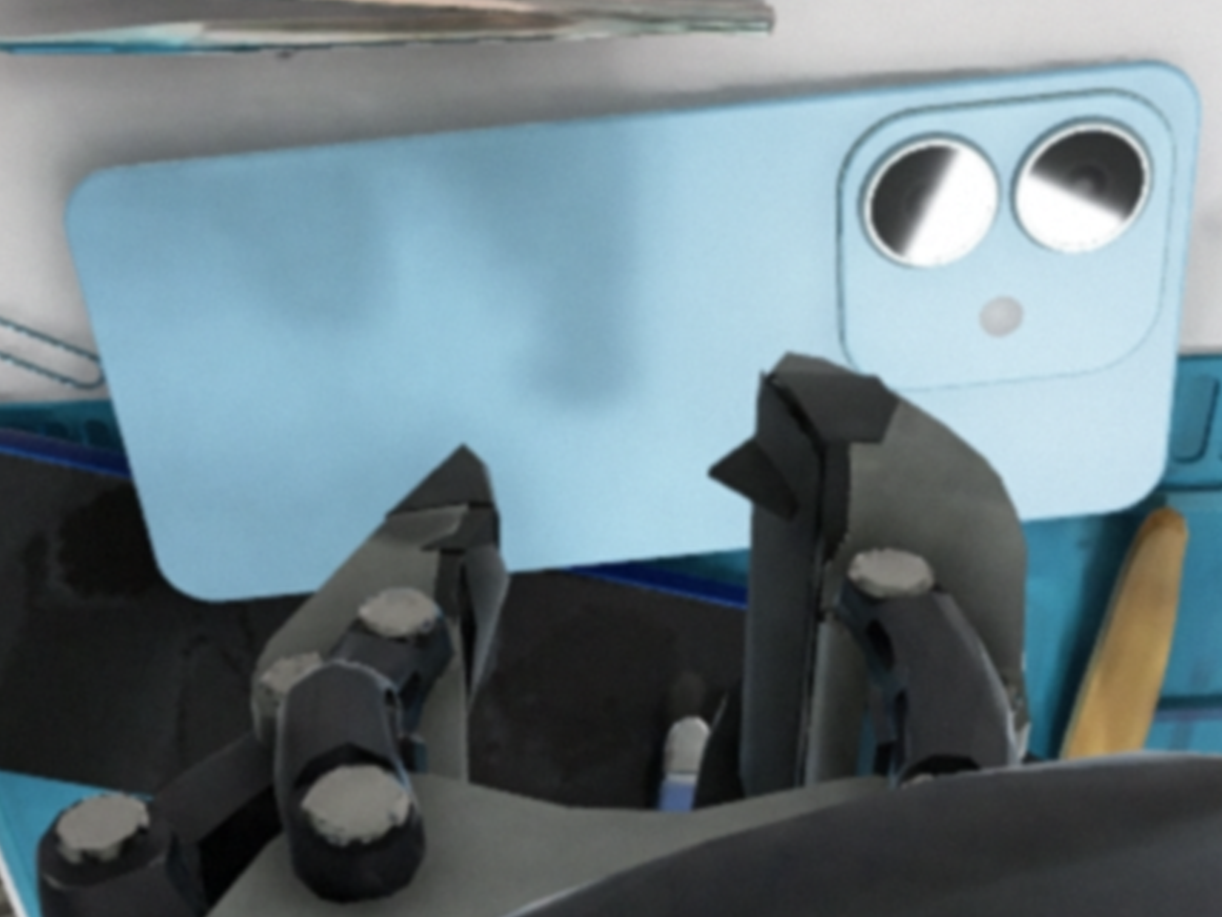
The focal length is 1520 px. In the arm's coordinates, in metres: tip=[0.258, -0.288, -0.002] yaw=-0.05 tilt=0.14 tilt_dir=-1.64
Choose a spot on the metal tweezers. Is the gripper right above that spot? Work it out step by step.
Metal tweezers: pixel (212, 38)
Where the gripper would land: (608, 351)
Error right in the image ≈ -0.055 m
Error up in the image ≈ 0.049 m
Image right, in the arm's axes = (cos(yaw), sin(yaw)) = (cos(-0.05), sin(-0.05)) = (0.999, -0.050)
Image up, in the arm's axes = (-sin(yaw), cos(yaw)) = (0.050, 0.999)
Move = error right × image right + error up × image up = -0.055 × (0.999, -0.050) + 0.049 × (0.050, 0.999) = (-0.052, 0.052) m
Goal = tip + move = (0.258, -0.288) + (-0.052, 0.052) = (0.206, -0.236) m
Length of the move = √((-0.052)² + 0.052²) = 0.074 m
Lined up (within 0.02 m)? 0.074 ≥ 0.02, so no
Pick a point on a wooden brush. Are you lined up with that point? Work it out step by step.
Wooden brush: pixel (1106, 689)
Where the gripper would land: (608, 351)
Error right in the image ≈ 0.087 m
Error up in the image ≈ -0.067 m
Image right, in the arm's axes = (cos(yaw), sin(yaw)) = (cos(-0.05), sin(-0.05)) = (0.999, -0.050)
Image up, in the arm's axes = (-sin(yaw), cos(yaw)) = (0.050, 0.999)
Move = error right × image right + error up × image up = 0.087 × (0.999, -0.050) + (-0.067) × (0.050, 0.999) = (0.084, -0.071) m
Goal = tip + move = (0.258, -0.288) + (0.084, -0.071) = (0.342, -0.359) m
Length of the move = √(0.084² + (-0.071)²) = 0.110 m
Lined up (within 0.02 m)? 0.110 ≥ 0.02, so no
